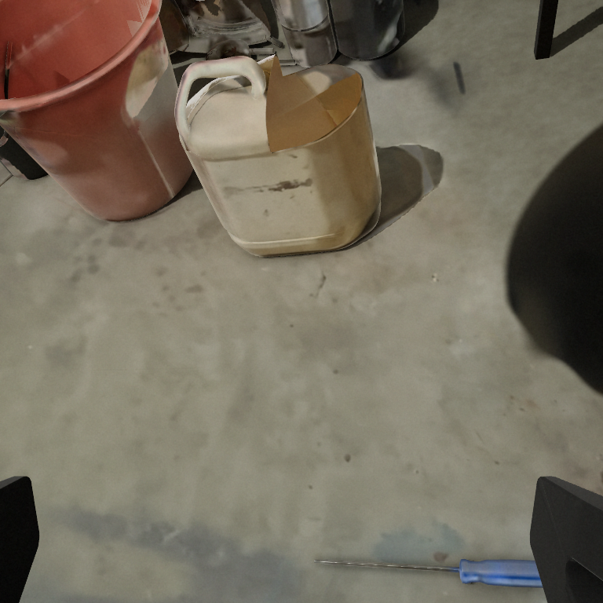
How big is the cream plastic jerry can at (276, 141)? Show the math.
Real span: about 27.4 cm
Edge pixels: (265, 58), (291, 255)
Apparent span = sqrt((291 - 265)^2 + (255 - 58)^2) = 199 px
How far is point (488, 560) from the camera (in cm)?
65.5
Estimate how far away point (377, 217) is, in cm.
90.2
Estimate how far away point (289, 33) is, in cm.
108.2
